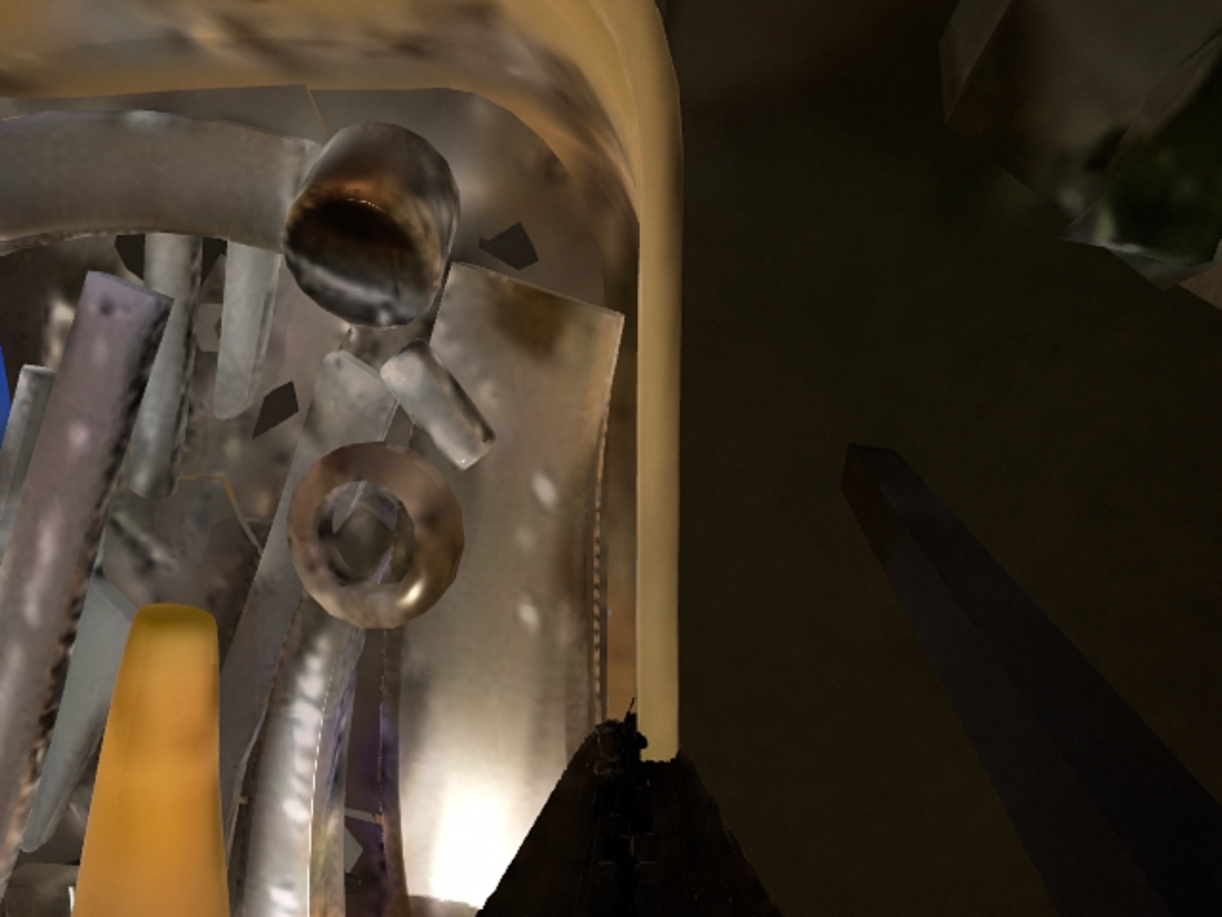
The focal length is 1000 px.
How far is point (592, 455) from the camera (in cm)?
11.4
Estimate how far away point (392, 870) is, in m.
0.125
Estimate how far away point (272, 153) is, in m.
0.108
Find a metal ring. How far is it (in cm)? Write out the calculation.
Location: (384, 465)
Endpoints: (334, 450), (416, 616)
Size in pixels = sqrt((416 - 334)^2 + (616 - 450)^2) = 185 px
Physical size ≈ 2.1 cm
Distance from the camera = focal length * physical size / size in pixels = 1000 * 2.1 / 185 = 11.4 cm
